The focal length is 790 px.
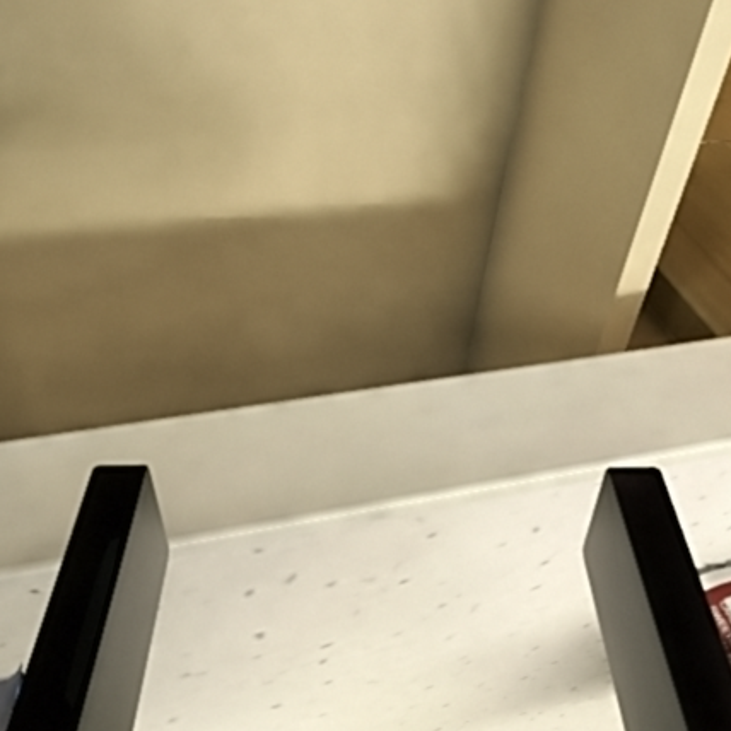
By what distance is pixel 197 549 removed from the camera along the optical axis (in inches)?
7.51

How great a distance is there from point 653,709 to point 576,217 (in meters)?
0.220

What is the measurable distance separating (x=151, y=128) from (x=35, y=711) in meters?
0.238

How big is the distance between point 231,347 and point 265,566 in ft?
0.607

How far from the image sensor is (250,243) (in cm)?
33.4

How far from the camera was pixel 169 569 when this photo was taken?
19.4 cm

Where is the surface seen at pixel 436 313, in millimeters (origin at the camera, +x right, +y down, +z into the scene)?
(35, -29, 393)

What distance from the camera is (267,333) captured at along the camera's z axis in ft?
1.227

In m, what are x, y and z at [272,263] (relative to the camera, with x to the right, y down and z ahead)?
(-0.041, -0.047, 0.345)

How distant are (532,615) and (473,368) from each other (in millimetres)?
174

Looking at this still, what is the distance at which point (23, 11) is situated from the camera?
0.243m

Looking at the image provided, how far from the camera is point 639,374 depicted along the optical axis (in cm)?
23.5

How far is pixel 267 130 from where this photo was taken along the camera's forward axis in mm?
297

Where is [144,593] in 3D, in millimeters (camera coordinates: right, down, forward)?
(-28, 28, 108)

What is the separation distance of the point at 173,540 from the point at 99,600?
0.317 ft

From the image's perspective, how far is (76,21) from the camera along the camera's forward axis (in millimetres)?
250

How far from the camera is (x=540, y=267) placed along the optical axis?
1.062ft
